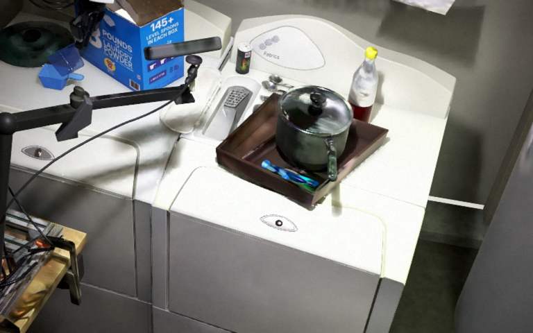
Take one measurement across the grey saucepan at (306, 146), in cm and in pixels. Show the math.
Real size ~ 17.3 cm
Endpoints: (276, 140), (341, 154)
Size in the image = sqrt((341 - 276)**2 + (154 - 140)**2) = 66 px
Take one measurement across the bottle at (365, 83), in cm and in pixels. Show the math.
Real size ~ 7.1 cm
Endpoints: (351, 81), (377, 86)
Size in the image = sqrt((377 - 351)**2 + (86 - 81)**2) = 26 px
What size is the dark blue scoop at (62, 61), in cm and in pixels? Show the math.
Real size ~ 8.0 cm
Endpoints: (54, 66), (79, 54)
Size in the image = sqrt((79 - 54)**2 + (66 - 54)**2) = 28 px
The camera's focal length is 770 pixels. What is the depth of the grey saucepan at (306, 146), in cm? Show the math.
Depth = focal length * real size / size in the image = 770 * 17.3 / 66 = 201.8 cm
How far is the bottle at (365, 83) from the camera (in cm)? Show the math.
Depth = focal length * real size / size in the image = 770 * 7.1 / 26 = 210.3 cm
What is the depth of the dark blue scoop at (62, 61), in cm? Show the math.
Depth = focal length * real size / size in the image = 770 * 8.0 / 28 = 220.0 cm
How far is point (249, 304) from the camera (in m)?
2.172
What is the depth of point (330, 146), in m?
1.906
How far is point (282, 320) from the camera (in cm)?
217.3
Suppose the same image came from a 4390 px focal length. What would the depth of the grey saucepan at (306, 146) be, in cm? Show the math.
Depth = focal length * real size / size in the image = 4390 * 17.3 / 66 = 1150.7 cm
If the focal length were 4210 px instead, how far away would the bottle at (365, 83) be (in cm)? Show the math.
Depth = focal length * real size / size in the image = 4210 * 7.1 / 26 = 1149.7 cm
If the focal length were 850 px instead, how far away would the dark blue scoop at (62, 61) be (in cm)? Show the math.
Depth = focal length * real size / size in the image = 850 * 8.0 / 28 = 242.9 cm
